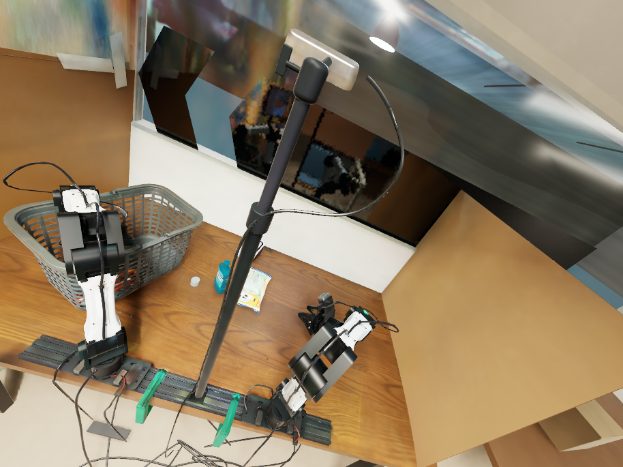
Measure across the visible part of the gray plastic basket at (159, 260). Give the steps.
Real span ≈ 37.7 cm
Edge pixels: (147, 183), (161, 276)
Span in pixels = √((161 - 147)² + (276 - 183)²) = 94 px
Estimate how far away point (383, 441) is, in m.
0.794
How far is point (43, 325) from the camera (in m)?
0.661
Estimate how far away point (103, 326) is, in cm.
53.4
